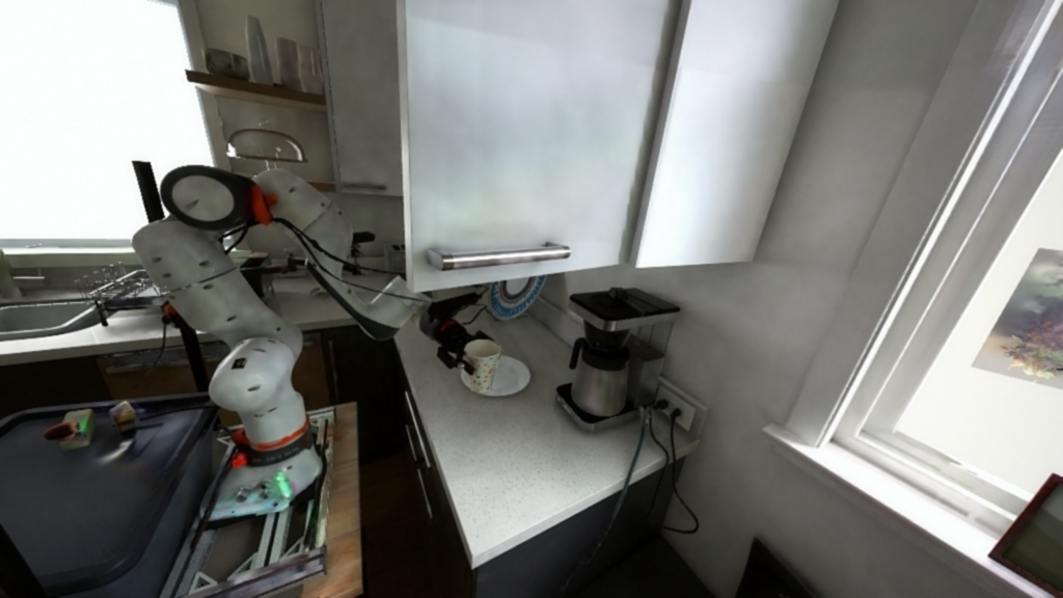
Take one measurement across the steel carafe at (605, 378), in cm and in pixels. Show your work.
True size ≈ 13.8 cm
Opposite edges: (575, 375), (626, 380)
Size in pixels = √((626 − 575)² + (380 − 375)²) = 51 px
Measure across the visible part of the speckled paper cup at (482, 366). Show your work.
True size ≈ 13.3 cm
Opposite edges: (482, 339), (482, 393)
Size in pixels = 393 − 339 = 54 px
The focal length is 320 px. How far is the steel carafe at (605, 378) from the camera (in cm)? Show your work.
Depth = focal length × true size ÷ size in pixels = 320 × 13.8 ÷ 51 = 86.6 cm
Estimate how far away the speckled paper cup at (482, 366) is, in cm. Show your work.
Depth = focal length × true size ÷ size in pixels = 320 × 13.3 ÷ 54 = 78.8 cm
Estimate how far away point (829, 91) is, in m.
0.58
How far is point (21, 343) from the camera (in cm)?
98.9
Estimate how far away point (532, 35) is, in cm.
31.5
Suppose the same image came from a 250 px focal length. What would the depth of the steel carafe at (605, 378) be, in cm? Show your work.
Depth = focal length × true size ÷ size in pixels = 250 × 13.8 ÷ 51 = 67.6 cm
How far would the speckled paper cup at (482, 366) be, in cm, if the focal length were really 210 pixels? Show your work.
Depth = focal length × true size ÷ size in pixels = 210 × 13.3 ÷ 54 = 51.7 cm
